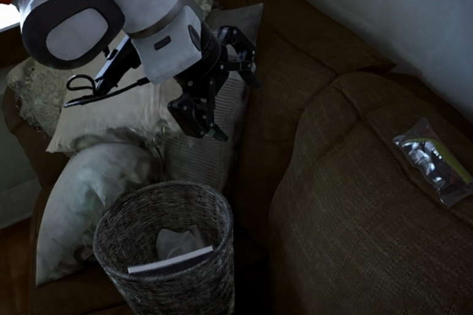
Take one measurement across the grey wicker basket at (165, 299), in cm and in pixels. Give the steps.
Real size ≈ 26.2 cm
Opposite edges: (93, 249), (233, 247)
Apparent size = √((233 - 93)² + (249 - 247)²) = 140 px
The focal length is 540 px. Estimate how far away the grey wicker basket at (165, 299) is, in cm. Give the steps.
Depth = focal length · real size / apparent size = 540 · 26.2 / 140 = 101.1 cm
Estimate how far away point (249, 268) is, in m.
1.252
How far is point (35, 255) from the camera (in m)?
1.472
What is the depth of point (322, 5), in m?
1.373
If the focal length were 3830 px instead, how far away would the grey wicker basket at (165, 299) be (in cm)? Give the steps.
Depth = focal length · real size / apparent size = 3830 · 26.2 / 140 = 716.8 cm
